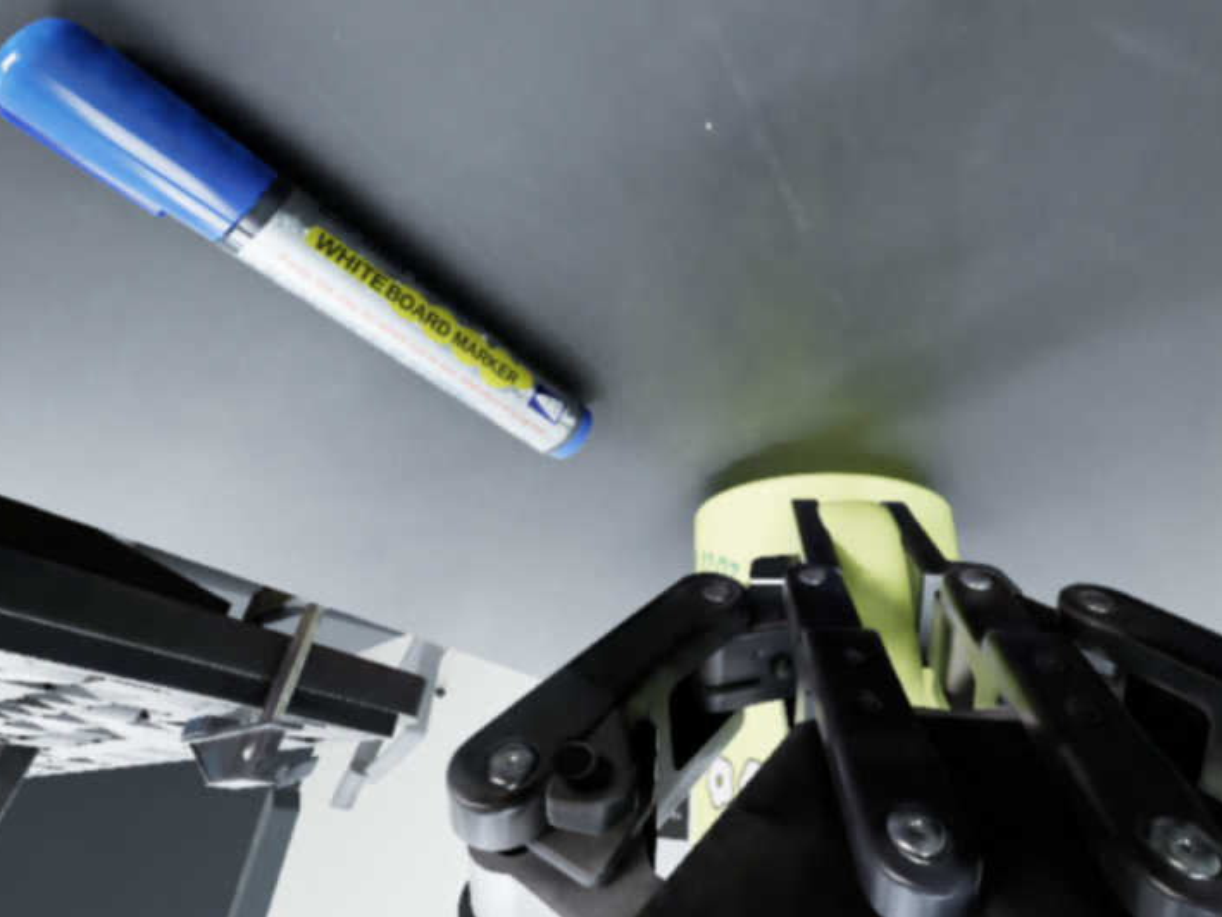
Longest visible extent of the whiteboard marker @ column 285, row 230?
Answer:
~3.5 inches
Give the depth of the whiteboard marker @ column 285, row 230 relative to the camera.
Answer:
~4.7 inches
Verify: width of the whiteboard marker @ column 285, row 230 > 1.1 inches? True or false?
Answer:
false
